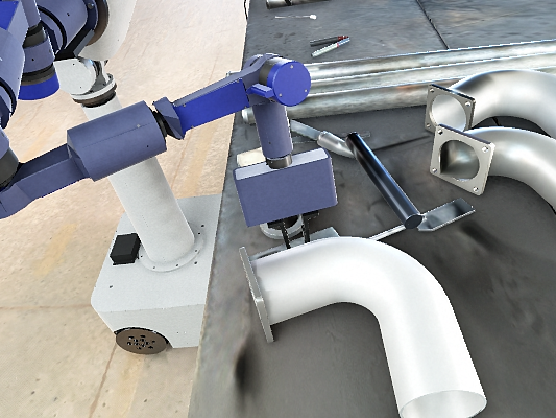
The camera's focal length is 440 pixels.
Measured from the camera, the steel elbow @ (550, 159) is 71.6 cm away.
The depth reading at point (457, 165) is 76.0 cm.
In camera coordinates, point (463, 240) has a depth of 72.6 cm.
